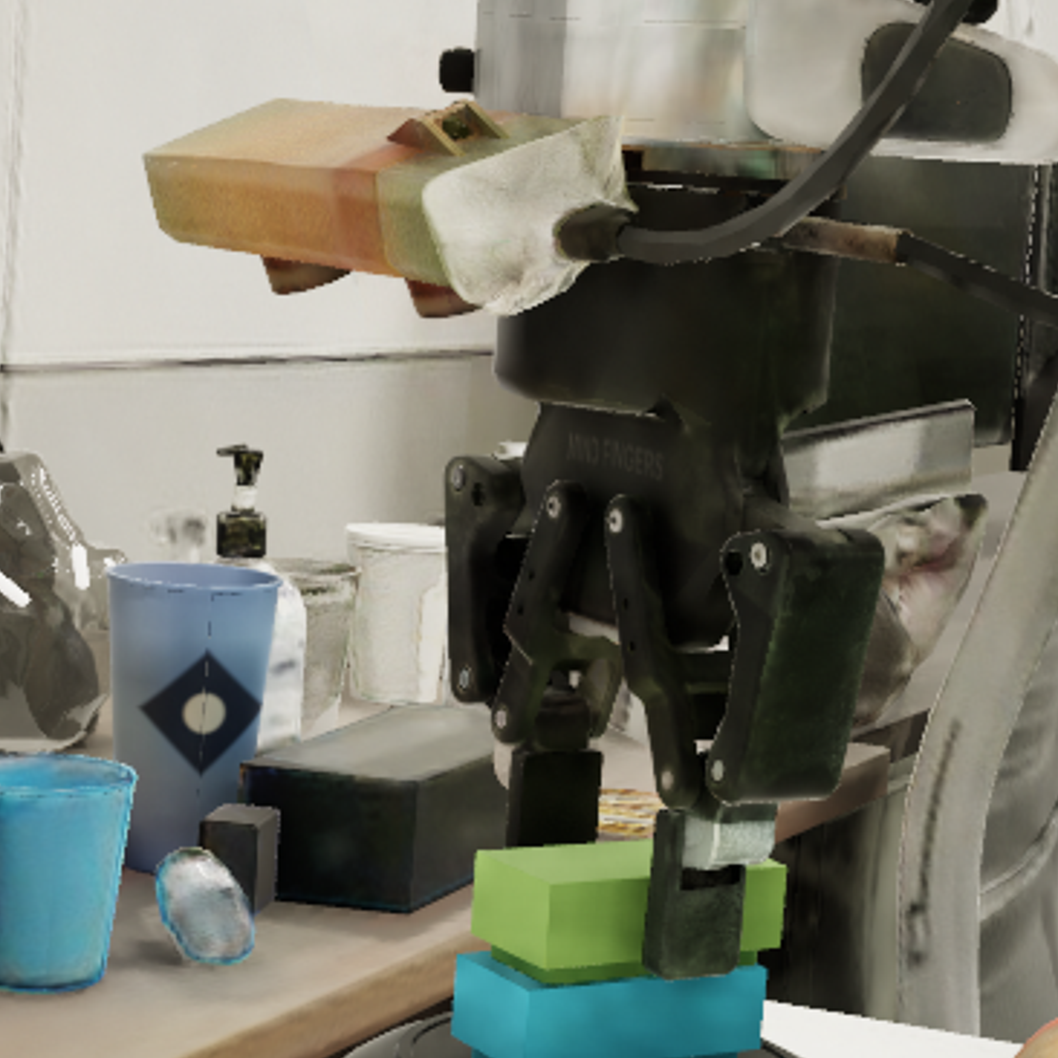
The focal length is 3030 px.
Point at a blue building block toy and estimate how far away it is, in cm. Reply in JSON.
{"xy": [530, 1018], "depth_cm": 66.2}
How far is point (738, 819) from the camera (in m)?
0.645
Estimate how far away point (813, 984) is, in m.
2.035
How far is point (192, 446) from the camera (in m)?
2.321
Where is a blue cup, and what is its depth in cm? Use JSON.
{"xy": [59, 923], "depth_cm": 122.5}
